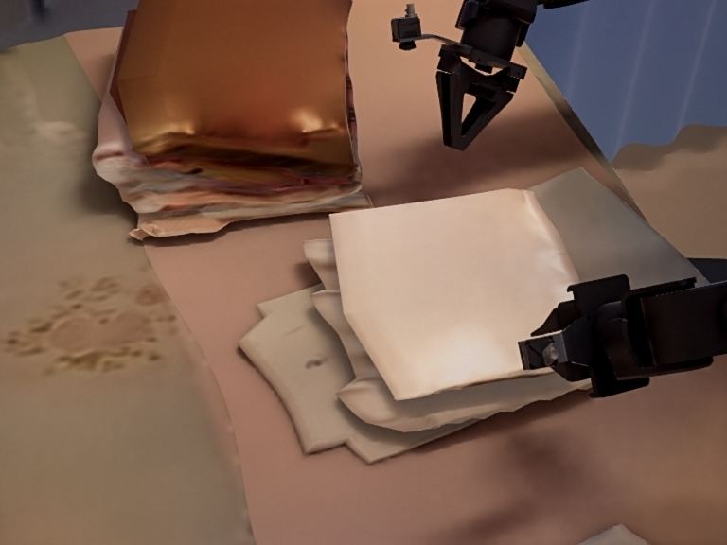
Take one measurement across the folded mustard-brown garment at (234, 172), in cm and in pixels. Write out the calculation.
Physical size: about 19.0 cm
Endpoints: (147, 160), (317, 184)
Apparent size = sqrt((317 - 147)^2 + (184 - 160)^2) = 172 px
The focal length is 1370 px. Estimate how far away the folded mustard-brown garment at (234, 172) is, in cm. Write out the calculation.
Distance from the camera = focal length * physical size / apparent size = 1370 * 19.0 / 172 = 151.3 cm
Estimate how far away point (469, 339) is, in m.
1.347
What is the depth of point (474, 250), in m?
1.422
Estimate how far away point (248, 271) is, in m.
1.487
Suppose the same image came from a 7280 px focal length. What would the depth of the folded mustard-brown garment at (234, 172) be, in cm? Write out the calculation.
Distance from the camera = focal length * physical size / apparent size = 7280 * 19.0 / 172 = 804.2 cm
